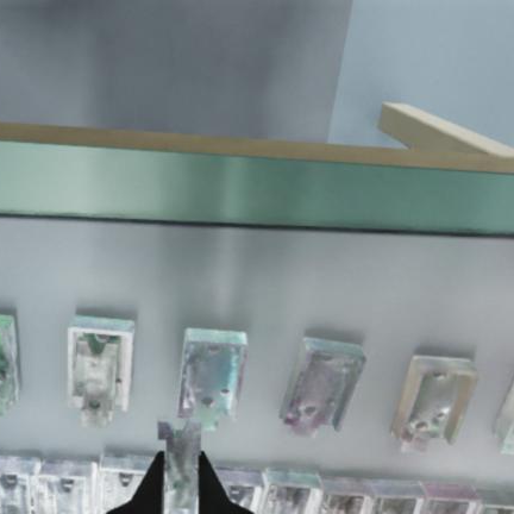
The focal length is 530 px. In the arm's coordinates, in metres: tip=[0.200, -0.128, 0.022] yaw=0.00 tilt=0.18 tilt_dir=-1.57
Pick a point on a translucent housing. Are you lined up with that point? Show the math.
Translucent housing: pixel (198, 375)
Where the gripper would land: (184, 417)
Offset right in the picture ≈ 0.005 m
Offset up in the picture ≈ 0.012 m
Picture right, in the arm's axes = (cos(yaw), sin(yaw)) = (cos(0.00), sin(0.00)) = (1.000, 0.000)
Picture up, in the arm's axes = (-sin(yaw), cos(yaw)) = (0.000, 1.000)
Move = offset right × picture right + offset up × picture up = 0.005 × (1.000, 0.000) + 0.012 × (0.000, 1.000) = (0.005, 0.012) m
Target = tip + move = (0.200, -0.128) + (0.005, 0.012) = (0.205, -0.116) m
Distance to move = √(0.005² + 0.012²) = 0.013 m
Lined up (within 0.02 m)? 0.013 < 0.02, so yes
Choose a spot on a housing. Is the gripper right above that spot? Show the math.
Housing: pixel (320, 378)
Where the gripper would land: (184, 417)
Offset right in the picture ≈ 0.043 m
Offset up in the picture ≈ 0.011 m
Picture right, in the arm's axes = (cos(yaw), sin(yaw)) = (cos(0.00), sin(0.00)) = (1.000, 0.000)
Picture up, in the arm's axes = (-sin(yaw), cos(yaw)) = (0.000, 1.000)
Move = offset right × picture right + offset up × picture up = 0.043 × (1.000, 0.000) + 0.011 × (0.000, 1.000) = (0.043, 0.011) m
Target = tip + move = (0.200, -0.128) + (0.043, 0.011) = (0.243, -0.117) m
Distance to move = √(0.043² + 0.011²) = 0.044 m
Lined up (within 0.02 m)? 0.044 ≥ 0.02, so no
